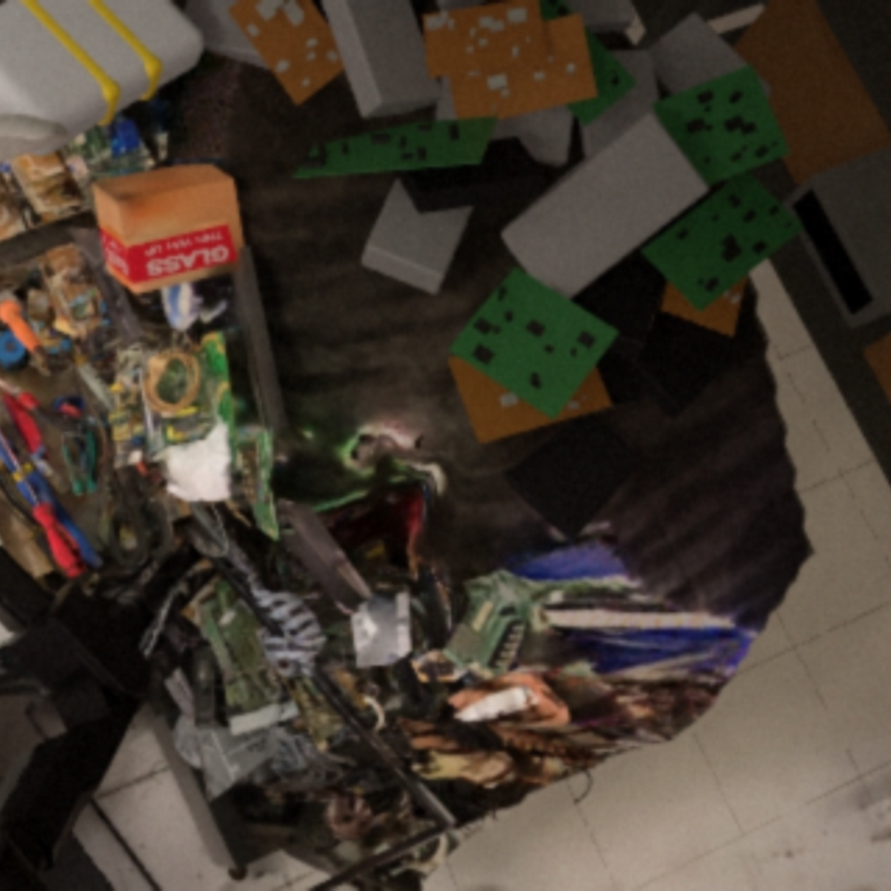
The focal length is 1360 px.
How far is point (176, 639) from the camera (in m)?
2.34
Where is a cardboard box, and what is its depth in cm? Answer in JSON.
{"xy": [190, 221], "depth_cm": 184.2}
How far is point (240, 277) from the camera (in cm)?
190.8
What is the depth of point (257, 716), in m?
2.22
